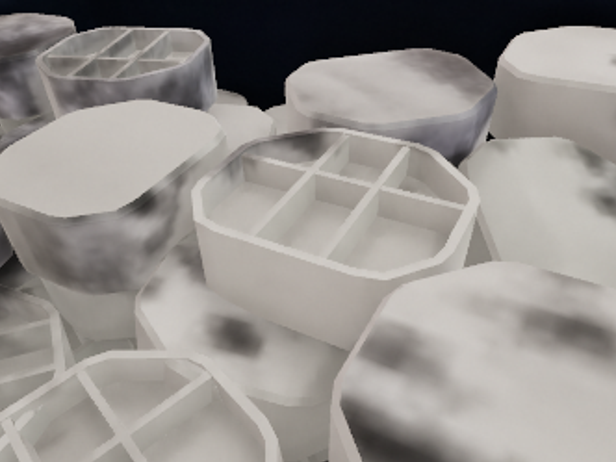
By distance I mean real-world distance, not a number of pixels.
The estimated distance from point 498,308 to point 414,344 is 0.013 m.
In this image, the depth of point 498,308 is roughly 0.067 m.
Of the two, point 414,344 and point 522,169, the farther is point 522,169.
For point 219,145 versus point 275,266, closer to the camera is point 275,266.
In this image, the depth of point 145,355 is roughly 0.078 m.
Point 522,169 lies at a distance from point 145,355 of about 0.086 m.
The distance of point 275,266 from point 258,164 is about 0.028 m.
